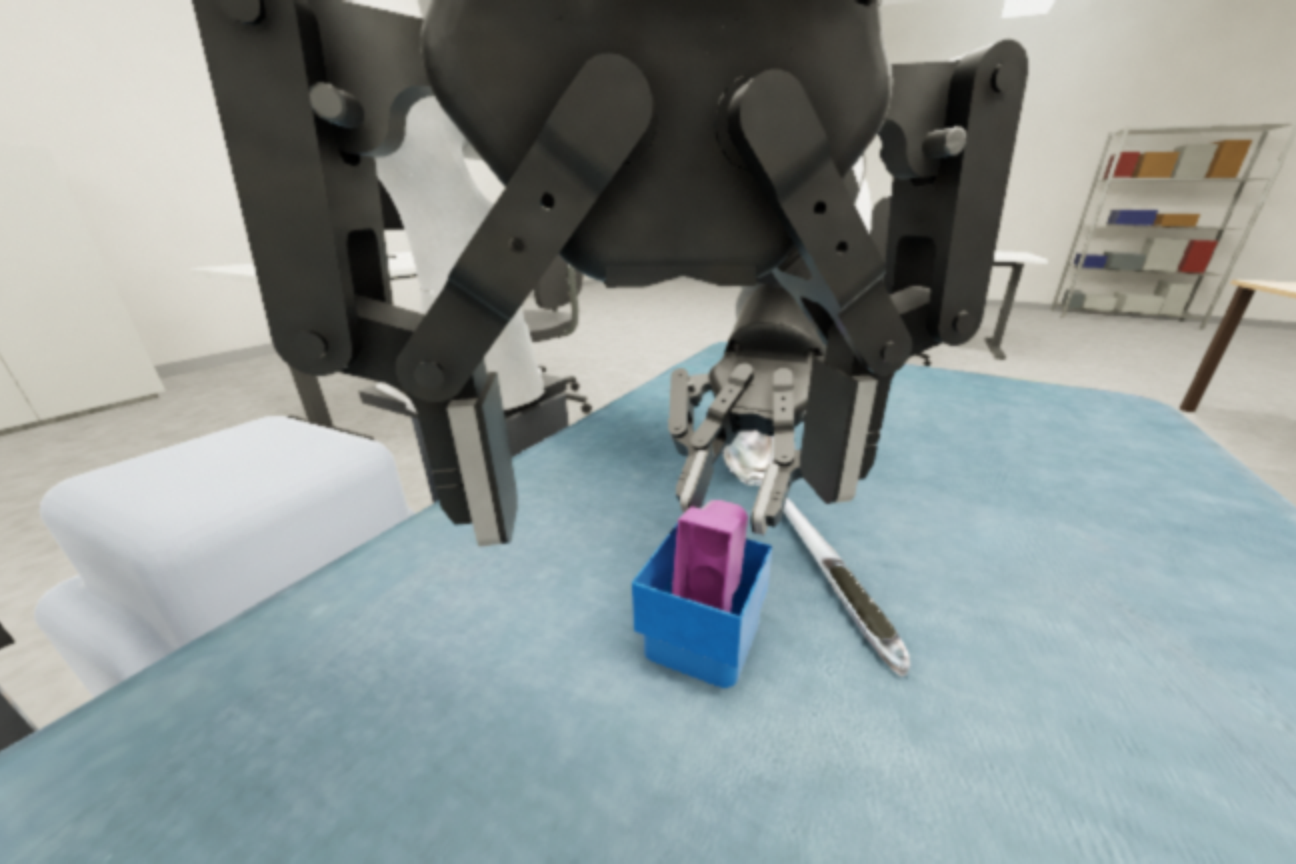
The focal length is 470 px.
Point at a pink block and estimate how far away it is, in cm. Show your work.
Location: (709, 559)
Edge pixels: (676, 550), (741, 558)
Apparent span = sqrt((741 - 676)**2 + (558 - 550)**2) = 65 px
True span ~ 3.8 cm
Depth = focal length * true span / apparent span = 470 * 3.8 / 65 = 27.5 cm
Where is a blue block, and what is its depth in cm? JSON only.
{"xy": [675, 631], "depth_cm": 25.7}
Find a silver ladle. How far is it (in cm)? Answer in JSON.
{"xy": [881, 641], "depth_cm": 28.4}
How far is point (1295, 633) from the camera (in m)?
0.307
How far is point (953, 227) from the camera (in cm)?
10.3
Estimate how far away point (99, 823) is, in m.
0.201
